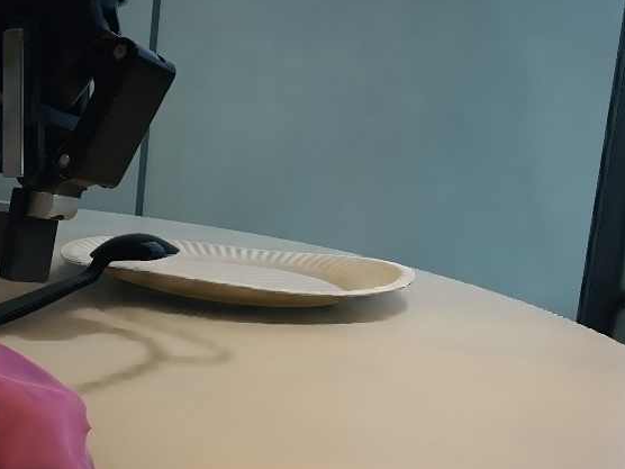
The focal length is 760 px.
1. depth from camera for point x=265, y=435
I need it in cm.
23.9 cm.
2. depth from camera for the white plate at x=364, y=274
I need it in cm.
51.9 cm.
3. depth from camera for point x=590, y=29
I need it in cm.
154.6 cm.
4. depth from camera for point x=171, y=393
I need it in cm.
26.9 cm.
